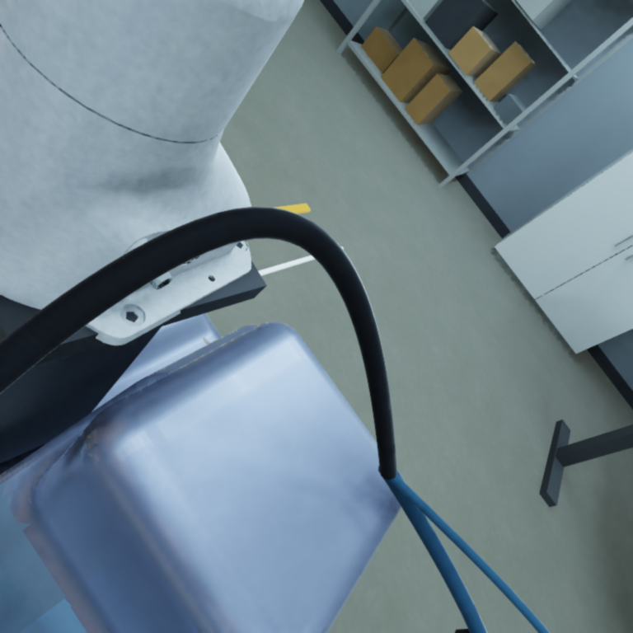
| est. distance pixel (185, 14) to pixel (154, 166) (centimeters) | 7 |
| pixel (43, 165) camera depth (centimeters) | 21 |
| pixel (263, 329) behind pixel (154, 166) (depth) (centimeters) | 16 |
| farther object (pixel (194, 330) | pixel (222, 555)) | pixel (194, 330) |
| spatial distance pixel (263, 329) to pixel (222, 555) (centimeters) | 17 |
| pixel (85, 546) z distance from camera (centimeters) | 31 |
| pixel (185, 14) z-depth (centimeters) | 16 |
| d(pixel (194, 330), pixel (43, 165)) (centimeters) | 57 |
